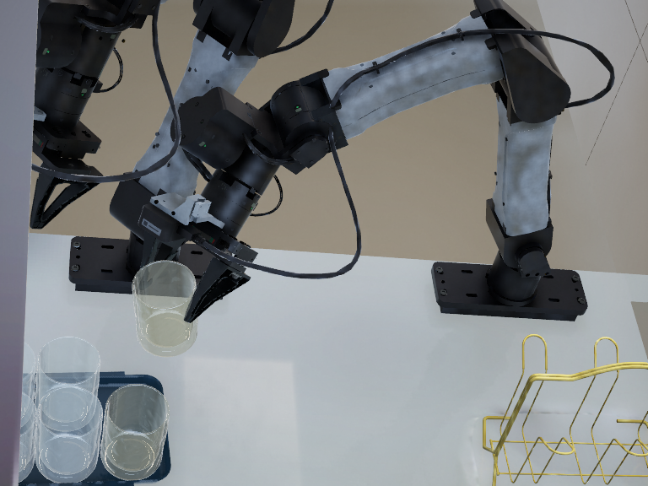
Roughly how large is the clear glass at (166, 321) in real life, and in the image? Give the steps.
Real span ≈ 10.7 cm
Edge pixels: (162, 260), (169, 357)
Span in pixels = sqrt((169 - 162)^2 + (357 - 260)^2) = 97 px
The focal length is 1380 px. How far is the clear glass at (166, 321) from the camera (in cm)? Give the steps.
Distance from the camera = focal length * real span / span in pixels = 1380 * 10.7 / 97 = 152.2 cm
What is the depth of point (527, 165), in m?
1.574
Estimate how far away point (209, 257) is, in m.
1.721
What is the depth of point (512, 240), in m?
1.658
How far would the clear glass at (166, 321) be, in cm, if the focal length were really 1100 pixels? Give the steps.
Distance from the camera = focal length * real span / span in pixels = 1100 * 10.7 / 97 = 121.3 cm
